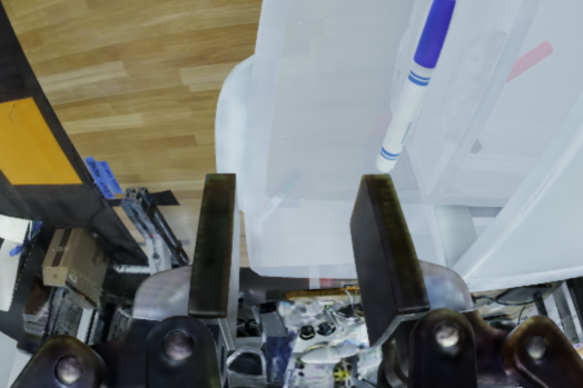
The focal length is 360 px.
**Question:** Left/right offset of the surface at (183, 89) with respect to the end effector?
**Answer:** Left: 12.5 centimeters.

**Question:** Quick sanity check: is the surface at (488, 234) closer than 30 centimeters to the end effector tips? Yes or no?
**Answer:** Yes.

**Question:** What's the approach-axis offset to the surface at (183, 89) from the fingertips?
**Answer:** 36.6 centimeters.

